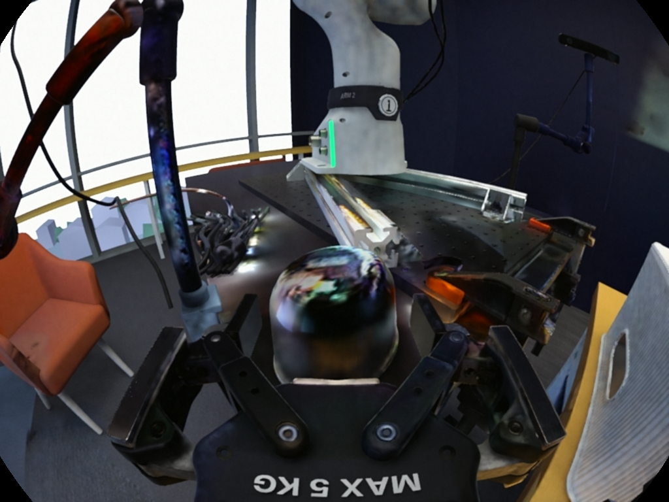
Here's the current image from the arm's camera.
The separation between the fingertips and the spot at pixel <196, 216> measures 13.8 inches.
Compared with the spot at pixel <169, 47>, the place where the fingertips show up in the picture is lower.
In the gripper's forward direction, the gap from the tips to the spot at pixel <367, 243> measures 2.6 inches.
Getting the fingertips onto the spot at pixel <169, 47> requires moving 4.0 inches to the left, 6.3 inches up and 0.4 inches forward.
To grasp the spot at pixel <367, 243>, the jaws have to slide right.
